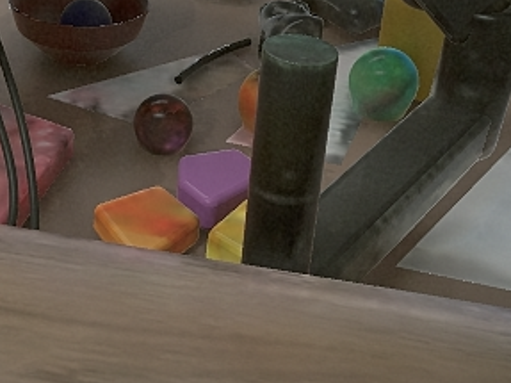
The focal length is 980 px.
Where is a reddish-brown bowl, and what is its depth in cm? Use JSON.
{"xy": [47, 8], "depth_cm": 92.1}
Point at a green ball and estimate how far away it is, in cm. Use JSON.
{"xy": [373, 82], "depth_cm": 79.8}
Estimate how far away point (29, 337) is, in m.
0.365
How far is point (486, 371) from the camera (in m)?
0.366
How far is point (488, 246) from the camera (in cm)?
65.8
